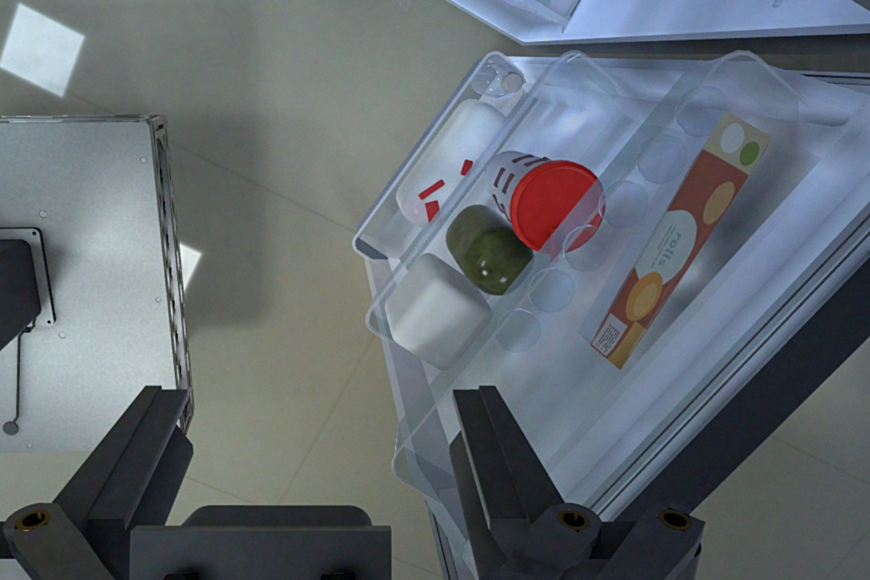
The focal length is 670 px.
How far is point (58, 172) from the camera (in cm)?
109.0
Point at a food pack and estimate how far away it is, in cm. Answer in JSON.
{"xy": [689, 213], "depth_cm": 52.0}
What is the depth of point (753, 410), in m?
0.459
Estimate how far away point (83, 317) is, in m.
1.175
